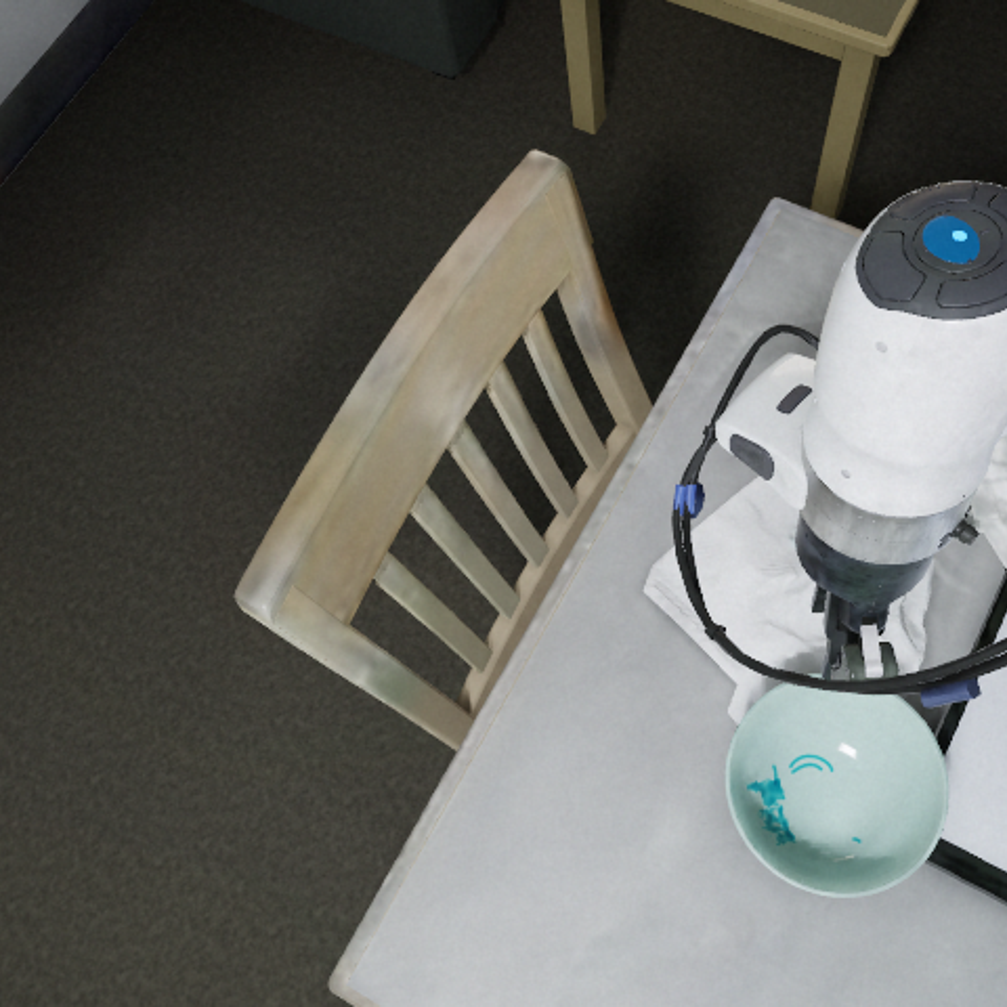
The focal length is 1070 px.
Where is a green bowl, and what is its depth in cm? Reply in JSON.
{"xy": [875, 815], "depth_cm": 77.8}
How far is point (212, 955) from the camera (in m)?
1.495
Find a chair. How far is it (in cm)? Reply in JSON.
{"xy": [324, 510], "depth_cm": 75.7}
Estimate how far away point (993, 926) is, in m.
0.758
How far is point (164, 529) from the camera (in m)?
1.735
